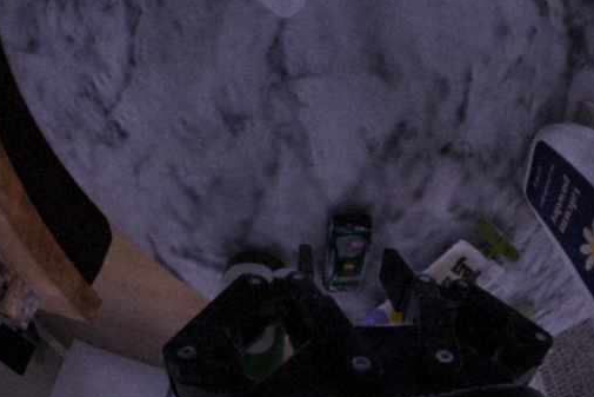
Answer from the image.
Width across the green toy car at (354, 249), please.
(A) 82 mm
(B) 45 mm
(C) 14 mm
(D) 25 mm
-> D
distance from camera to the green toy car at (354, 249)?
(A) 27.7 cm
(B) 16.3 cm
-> B
